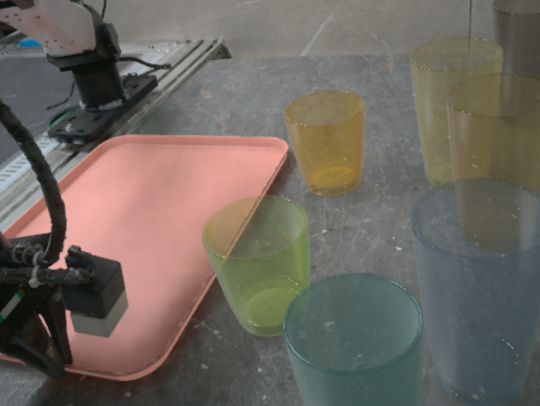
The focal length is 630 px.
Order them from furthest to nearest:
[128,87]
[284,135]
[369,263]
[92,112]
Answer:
1. [128,87]
2. [92,112]
3. [284,135]
4. [369,263]

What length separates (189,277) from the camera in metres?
0.592

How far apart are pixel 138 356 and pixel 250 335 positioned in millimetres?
93

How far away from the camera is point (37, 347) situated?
46.7cm

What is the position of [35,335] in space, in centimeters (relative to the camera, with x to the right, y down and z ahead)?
(-17.2, 9.7, 46.3)

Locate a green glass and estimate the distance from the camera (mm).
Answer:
(254, 259), 457 mm

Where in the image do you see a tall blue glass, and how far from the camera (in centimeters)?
(504, 243), 42.3 centimeters

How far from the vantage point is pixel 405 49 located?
1.061m

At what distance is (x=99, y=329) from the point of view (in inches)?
16.86

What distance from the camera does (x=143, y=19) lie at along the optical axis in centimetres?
120.2

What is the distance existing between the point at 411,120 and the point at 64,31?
435 millimetres

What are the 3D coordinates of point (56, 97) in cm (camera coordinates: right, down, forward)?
(-35.6, -17.5, 104.4)

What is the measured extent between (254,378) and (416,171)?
315mm

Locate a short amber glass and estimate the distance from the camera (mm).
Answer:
[328, 153], 634 mm

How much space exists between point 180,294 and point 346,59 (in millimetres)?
560

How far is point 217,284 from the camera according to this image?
23.00 inches

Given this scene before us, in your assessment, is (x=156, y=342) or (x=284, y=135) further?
(x=284, y=135)

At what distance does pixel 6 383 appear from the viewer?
524 millimetres

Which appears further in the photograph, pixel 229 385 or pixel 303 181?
pixel 303 181

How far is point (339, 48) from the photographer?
1101mm
